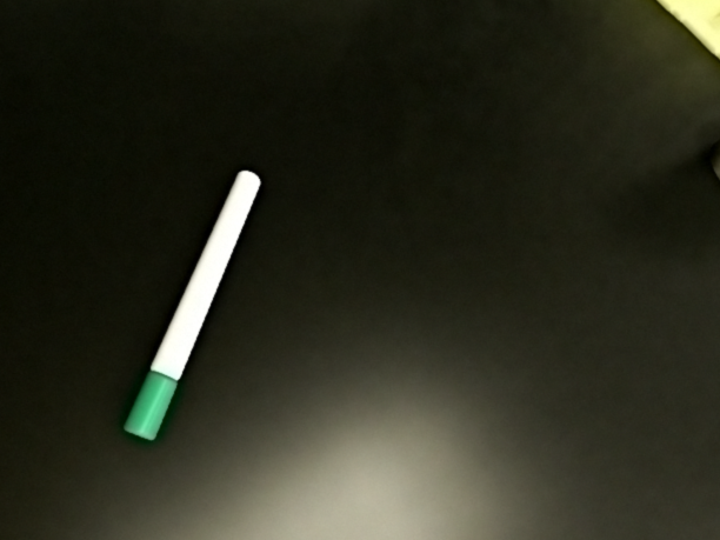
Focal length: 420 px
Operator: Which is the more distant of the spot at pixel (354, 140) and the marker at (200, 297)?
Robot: the spot at pixel (354, 140)
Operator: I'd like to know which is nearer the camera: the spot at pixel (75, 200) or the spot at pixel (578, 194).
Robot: the spot at pixel (75, 200)
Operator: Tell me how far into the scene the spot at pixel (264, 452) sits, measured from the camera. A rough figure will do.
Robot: 20 centimeters
